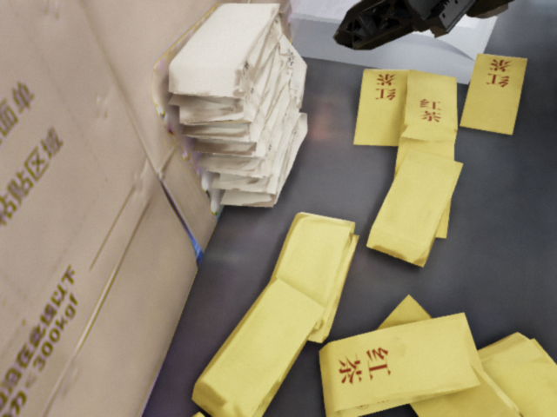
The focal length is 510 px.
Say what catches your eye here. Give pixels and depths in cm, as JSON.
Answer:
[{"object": "white sachet", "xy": [230, 28], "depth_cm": 43.9}, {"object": "yellow sachet", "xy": [257, 351], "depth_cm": 42.2}]

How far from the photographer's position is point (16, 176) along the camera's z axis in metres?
0.278

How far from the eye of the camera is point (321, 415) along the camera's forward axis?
0.413 metres

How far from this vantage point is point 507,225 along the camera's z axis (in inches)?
19.70

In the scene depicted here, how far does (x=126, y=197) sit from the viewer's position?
390 mm

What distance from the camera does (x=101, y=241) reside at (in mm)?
363

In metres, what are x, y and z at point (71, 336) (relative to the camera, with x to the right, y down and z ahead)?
(-0.136, 0.085, 0.339)

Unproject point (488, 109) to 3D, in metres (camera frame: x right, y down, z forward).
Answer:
(0.241, -0.113, 0.590)

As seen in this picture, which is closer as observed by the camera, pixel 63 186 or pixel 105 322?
pixel 63 186

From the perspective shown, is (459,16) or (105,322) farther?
(105,322)

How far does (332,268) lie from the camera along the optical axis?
18.24 inches

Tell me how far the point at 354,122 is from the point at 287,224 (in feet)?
0.553

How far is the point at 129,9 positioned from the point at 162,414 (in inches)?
12.67

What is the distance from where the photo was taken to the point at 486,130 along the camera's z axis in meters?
0.583

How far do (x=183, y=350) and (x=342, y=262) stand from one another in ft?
0.548

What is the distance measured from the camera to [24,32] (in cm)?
27.2

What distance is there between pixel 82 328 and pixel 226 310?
16.0cm
